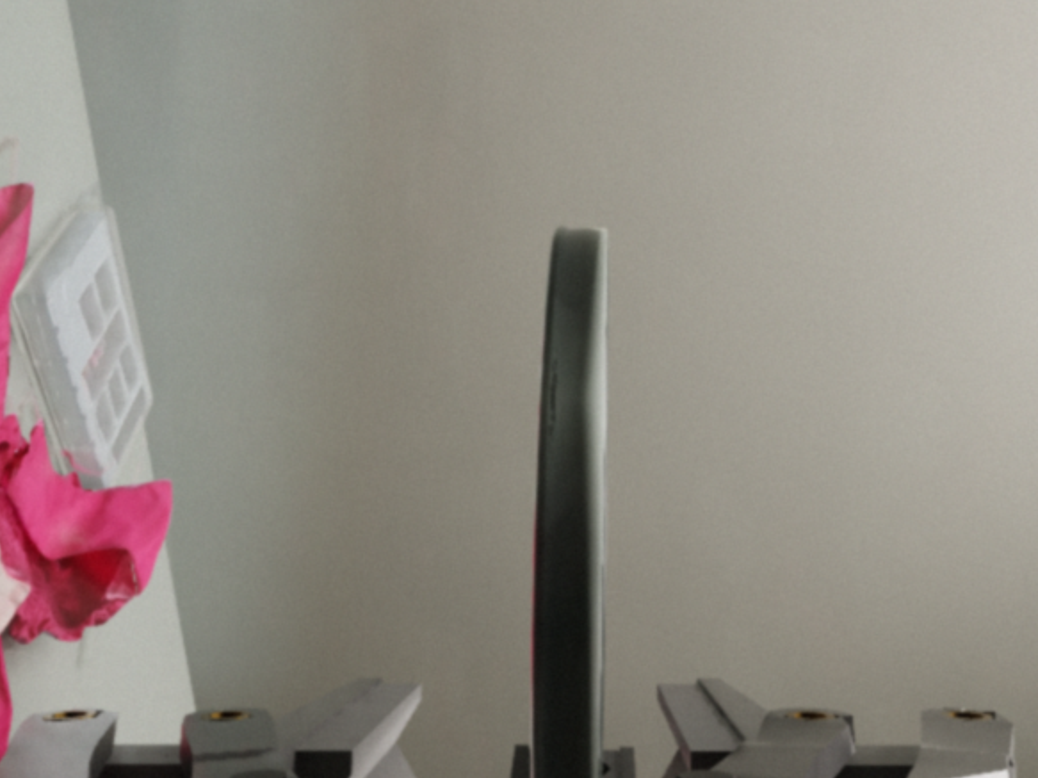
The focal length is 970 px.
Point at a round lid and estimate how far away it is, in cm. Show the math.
Position in the image: (575, 761)
Opposite edges: (534, 521), (606, 522)
Size in pixels = √((606 − 534)² + (522 − 521)²) = 72 px
Real size ≈ 1.5 cm
Distance from the camera = focal length × real size / size in pixels = 970 × 1.5 / 72 = 20.2 cm
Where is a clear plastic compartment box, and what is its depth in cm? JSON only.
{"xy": [81, 266], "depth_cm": 55.9}
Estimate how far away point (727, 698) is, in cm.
16.0
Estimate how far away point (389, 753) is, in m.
0.172
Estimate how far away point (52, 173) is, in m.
0.572
